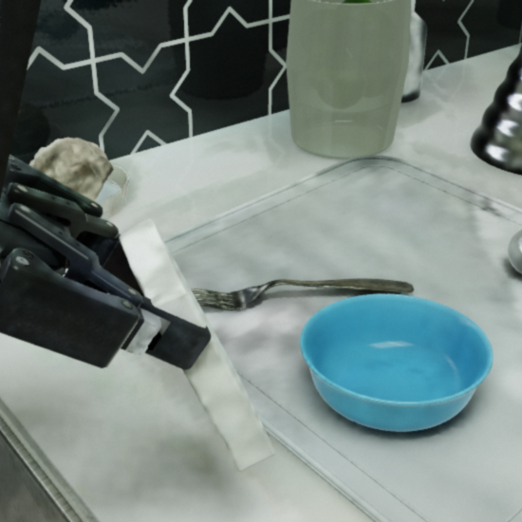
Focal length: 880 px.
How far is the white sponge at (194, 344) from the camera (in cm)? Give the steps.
Actual span ~ 13.1 cm
Endpoints: (131, 228), (259, 462)
Span in the image = sqrt((259 - 131)**2 + (462 - 228)**2) = 267 px
Depth = focal length * actual span / span in the image = 880 * 13.1 / 267 = 43.2 cm
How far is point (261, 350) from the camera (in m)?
0.614
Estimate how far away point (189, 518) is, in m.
0.488
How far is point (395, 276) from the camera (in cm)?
69.3
